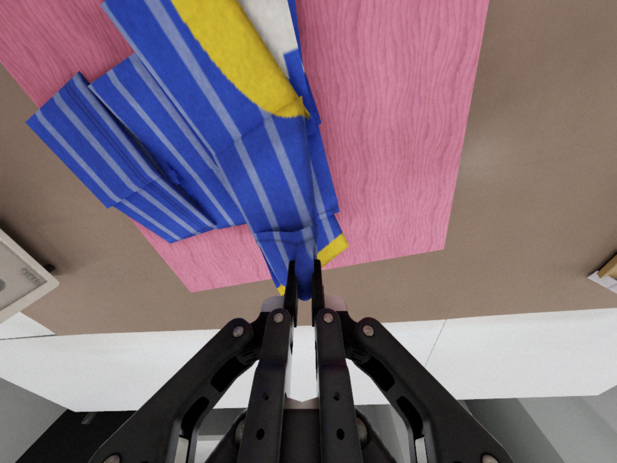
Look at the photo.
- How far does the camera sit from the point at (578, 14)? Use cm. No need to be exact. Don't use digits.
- twenty-one centimetres
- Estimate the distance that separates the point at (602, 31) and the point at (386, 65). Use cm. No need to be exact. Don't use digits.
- thirty-one centimetres
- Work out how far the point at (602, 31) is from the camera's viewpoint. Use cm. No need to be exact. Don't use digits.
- twenty-two centimetres
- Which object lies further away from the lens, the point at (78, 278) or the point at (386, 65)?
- the point at (78, 278)
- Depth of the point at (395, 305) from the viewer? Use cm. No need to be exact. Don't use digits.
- forty-seven centimetres
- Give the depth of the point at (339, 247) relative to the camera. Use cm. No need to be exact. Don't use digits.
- nineteen centimetres
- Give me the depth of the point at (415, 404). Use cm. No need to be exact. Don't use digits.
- seven centimetres
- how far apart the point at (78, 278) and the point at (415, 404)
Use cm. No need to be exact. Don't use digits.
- sixty-eight centimetres
